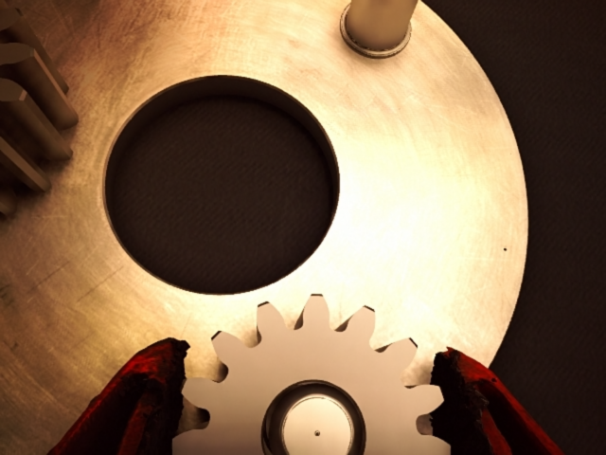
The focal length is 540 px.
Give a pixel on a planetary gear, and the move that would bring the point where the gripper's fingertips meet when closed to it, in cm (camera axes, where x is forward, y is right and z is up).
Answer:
(371, 386), offset (-1.7, 1.0, 0.6)

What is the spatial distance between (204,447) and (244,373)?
0.012 meters

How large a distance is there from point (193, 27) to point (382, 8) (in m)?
0.045

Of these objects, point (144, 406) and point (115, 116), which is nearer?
point (144, 406)

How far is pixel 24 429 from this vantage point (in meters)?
0.101

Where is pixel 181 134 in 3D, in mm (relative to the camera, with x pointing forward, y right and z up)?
(130, -29, 22)

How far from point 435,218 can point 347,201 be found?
20 mm

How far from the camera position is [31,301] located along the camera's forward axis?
10.8cm

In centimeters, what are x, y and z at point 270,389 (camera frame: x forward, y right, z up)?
(8.2, -0.5, -2.4)

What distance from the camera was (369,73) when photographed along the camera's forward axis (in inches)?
5.08

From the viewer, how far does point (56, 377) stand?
10.4 centimetres

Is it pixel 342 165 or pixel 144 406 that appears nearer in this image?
pixel 144 406

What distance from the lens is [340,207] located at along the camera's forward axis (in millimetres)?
119

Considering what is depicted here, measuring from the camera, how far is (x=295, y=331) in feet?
0.279

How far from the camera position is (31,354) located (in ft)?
0.344

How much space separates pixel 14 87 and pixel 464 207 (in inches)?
3.63

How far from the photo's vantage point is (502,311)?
114 mm
